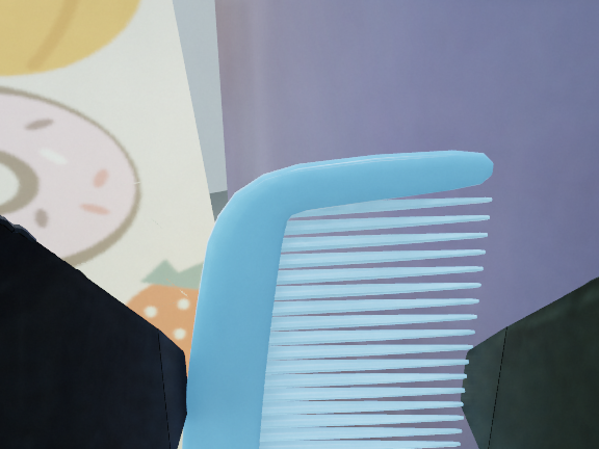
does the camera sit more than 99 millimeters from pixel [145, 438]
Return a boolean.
false
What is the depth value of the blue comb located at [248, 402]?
92 millimeters
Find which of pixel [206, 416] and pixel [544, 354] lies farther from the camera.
pixel [206, 416]
